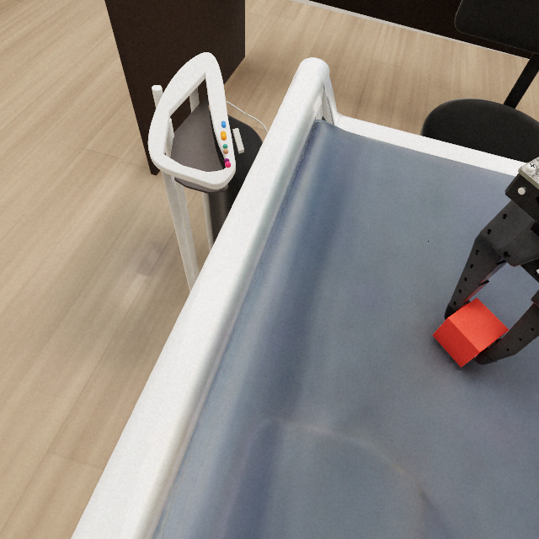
> Can the hand, opened 9 centimetres, get around the red cube? (Y/N)
Y
